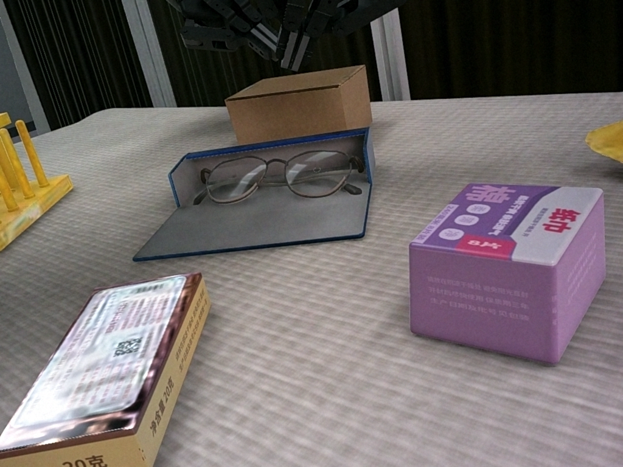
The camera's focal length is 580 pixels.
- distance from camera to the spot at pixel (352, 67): 58.2 cm
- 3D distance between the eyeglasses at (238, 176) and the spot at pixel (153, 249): 9.6 cm
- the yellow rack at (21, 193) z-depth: 54.4 cm
